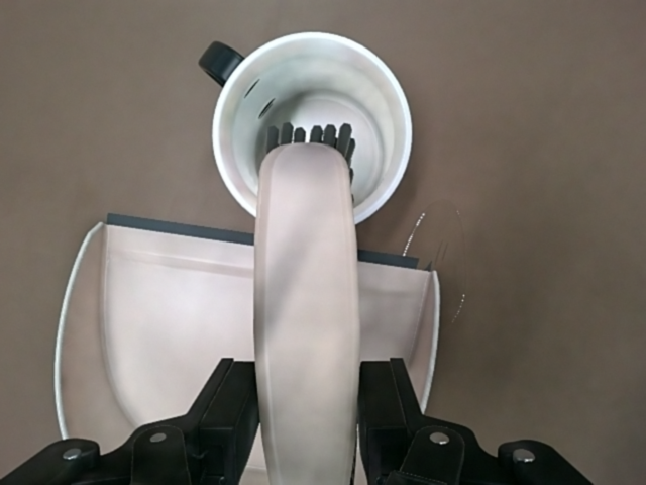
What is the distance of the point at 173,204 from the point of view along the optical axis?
310mm

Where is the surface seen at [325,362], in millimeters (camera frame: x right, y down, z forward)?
(1, 39, 150)

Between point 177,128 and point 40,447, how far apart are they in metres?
0.240

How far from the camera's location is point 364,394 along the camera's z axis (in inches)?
5.68

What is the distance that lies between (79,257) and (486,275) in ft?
0.850

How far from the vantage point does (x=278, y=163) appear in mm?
157

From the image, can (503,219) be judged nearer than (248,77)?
No

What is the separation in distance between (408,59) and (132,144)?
18.9 cm

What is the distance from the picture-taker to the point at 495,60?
0.975ft

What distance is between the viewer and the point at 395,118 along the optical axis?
0.225 metres

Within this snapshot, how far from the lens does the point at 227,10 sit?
0.989ft

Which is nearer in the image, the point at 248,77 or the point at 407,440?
the point at 407,440

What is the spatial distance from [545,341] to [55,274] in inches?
13.06

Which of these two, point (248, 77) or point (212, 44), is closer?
point (248, 77)

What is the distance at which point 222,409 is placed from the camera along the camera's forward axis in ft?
0.447

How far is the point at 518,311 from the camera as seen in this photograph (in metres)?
0.306

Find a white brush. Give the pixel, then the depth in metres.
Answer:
[302, 219], 0.155 metres

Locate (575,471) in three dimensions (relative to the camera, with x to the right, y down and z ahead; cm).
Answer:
(5.4, 4.9, 10.0)
